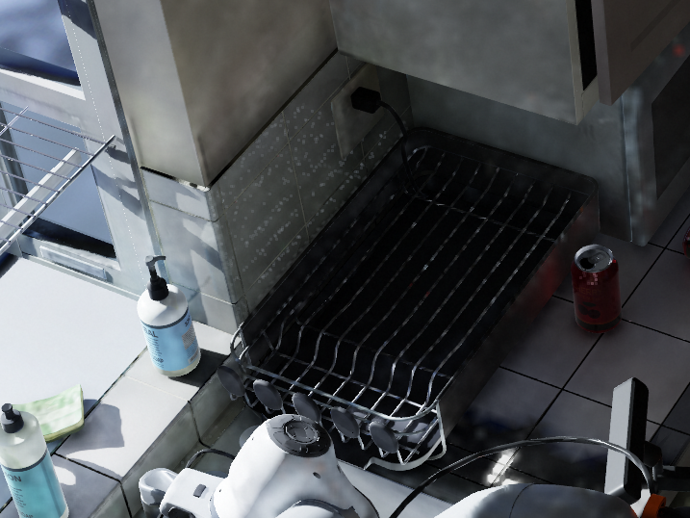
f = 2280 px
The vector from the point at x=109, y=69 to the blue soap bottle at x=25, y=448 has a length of 49cm.
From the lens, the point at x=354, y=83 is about 321cm away.
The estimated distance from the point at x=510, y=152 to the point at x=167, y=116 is 61cm.
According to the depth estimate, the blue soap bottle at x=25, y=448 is 284cm from the camera.
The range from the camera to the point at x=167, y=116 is 293cm.
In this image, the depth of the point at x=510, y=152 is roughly 332cm.
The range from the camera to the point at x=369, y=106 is 320cm.
